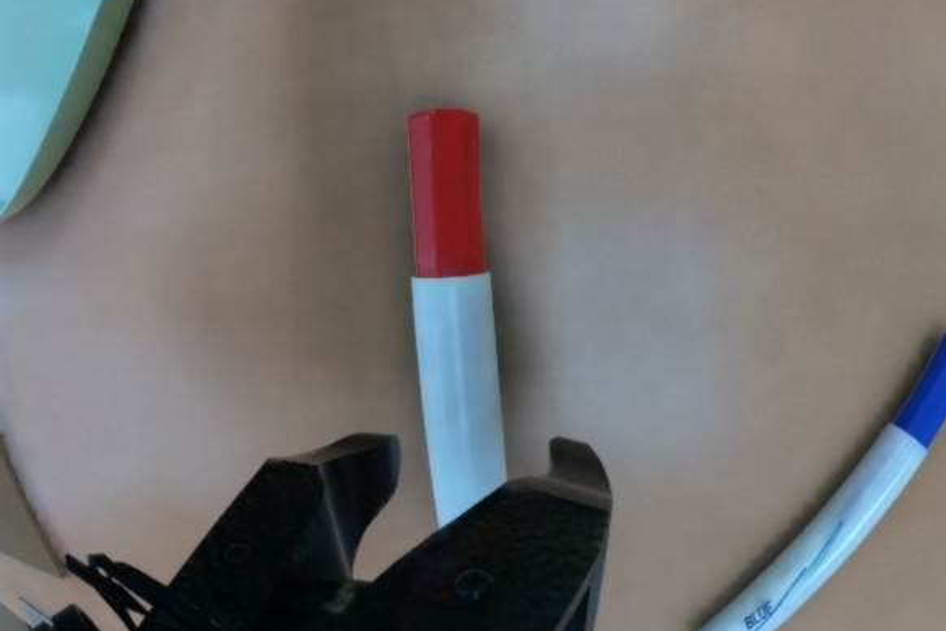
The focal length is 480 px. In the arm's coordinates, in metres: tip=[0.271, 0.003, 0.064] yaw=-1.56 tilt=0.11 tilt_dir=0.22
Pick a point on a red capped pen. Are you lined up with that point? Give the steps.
Red capped pen: pixel (454, 306)
Going straight down, the gripper lands at: (483, 424)
Offset right in the picture: about -0.005 m
Offset up in the picture: about 0.026 m
Picture right, in the arm's axes = (cos(yaw), sin(yaw)) = (cos(-1.56), sin(-1.56)) = (0.011, -1.000)
Picture up, in the arm's axes = (-sin(yaw), cos(yaw)) = (1.000, 0.011)
Move = offset right * picture right + offset up * picture up = -0.005 * (0.011, -1.000) + 0.026 * (1.000, 0.011) = (0.026, 0.005) m
Goal = tip + move = (0.271, 0.003) + (0.026, 0.005) = (0.297, 0.008) m
Length of the move = sqrt(0.026^2 + 0.005^2) = 0.026 m
Lined up (within 0.02 m)? 0.026 >= 0.02, so no
